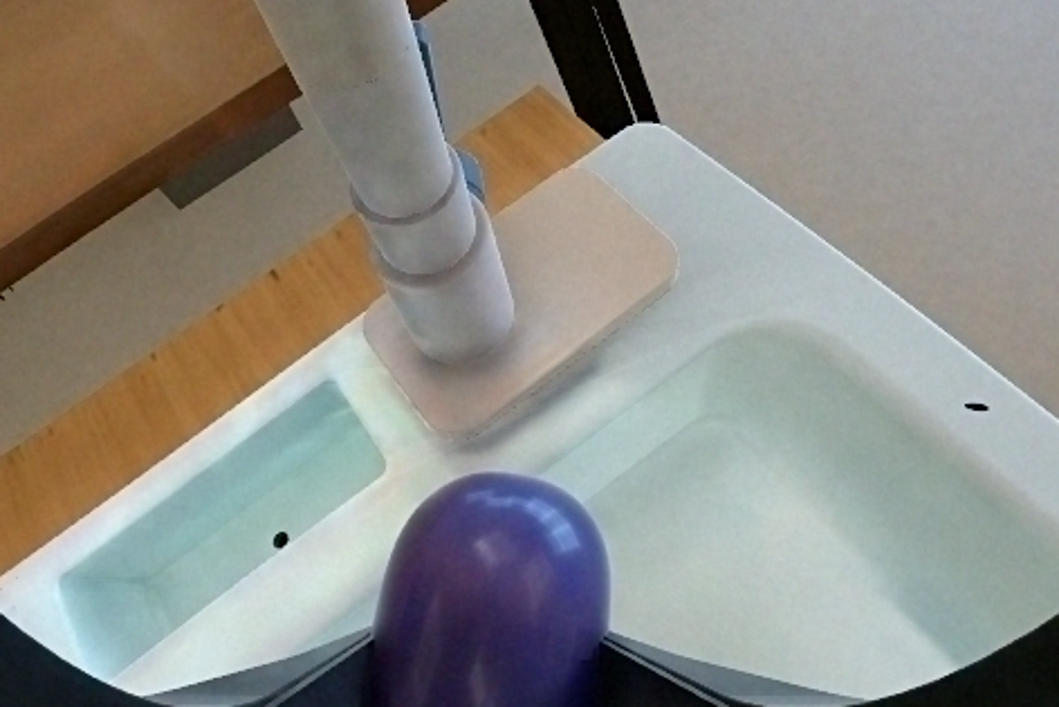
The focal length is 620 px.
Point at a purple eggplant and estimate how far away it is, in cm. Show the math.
Position in the image: (481, 658)
Opposite edges: (375, 639), (598, 644)
Size in the image = sqrt((598 - 375)^2 + (644 - 639)^2) = 223 px
Actual size ≈ 3.4 cm
Depth = focal length * actual size / size in the image = 620 * 3.4 / 223 = 9.5 cm
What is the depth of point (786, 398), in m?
0.187
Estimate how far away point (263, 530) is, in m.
0.206
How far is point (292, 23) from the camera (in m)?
0.079
